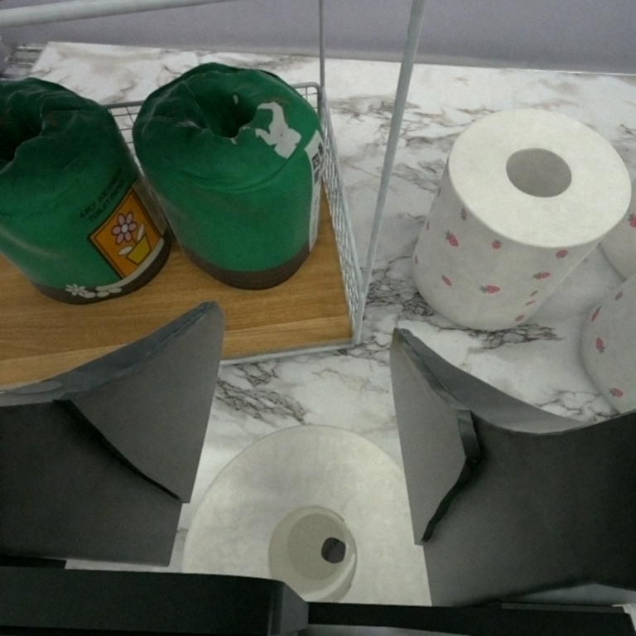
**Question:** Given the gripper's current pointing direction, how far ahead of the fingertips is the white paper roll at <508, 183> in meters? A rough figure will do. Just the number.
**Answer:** 0.14

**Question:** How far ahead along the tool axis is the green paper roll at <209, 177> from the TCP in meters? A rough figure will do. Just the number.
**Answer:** 0.12

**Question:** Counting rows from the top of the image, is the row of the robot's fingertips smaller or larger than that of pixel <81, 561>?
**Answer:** smaller

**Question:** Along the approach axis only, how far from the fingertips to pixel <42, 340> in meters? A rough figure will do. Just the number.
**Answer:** 0.09

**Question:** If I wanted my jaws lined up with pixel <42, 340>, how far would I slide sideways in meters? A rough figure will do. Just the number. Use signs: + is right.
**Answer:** -0.21

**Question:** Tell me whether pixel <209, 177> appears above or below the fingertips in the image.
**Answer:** above

